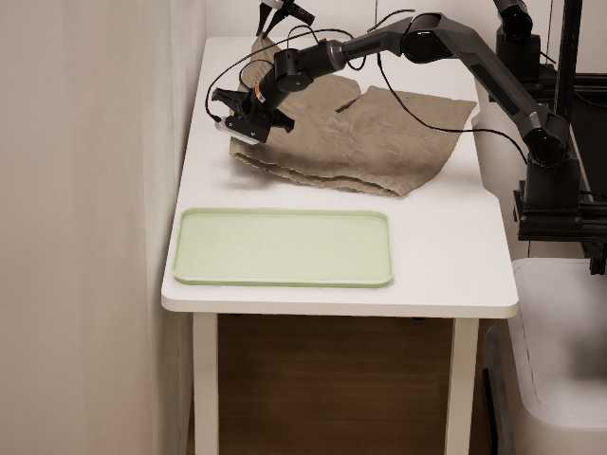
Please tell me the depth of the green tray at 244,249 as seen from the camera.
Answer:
That's 9.4 ft.
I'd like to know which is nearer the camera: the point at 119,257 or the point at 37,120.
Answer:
The point at 37,120 is closer to the camera.
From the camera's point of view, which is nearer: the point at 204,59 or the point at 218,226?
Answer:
The point at 218,226 is in front.
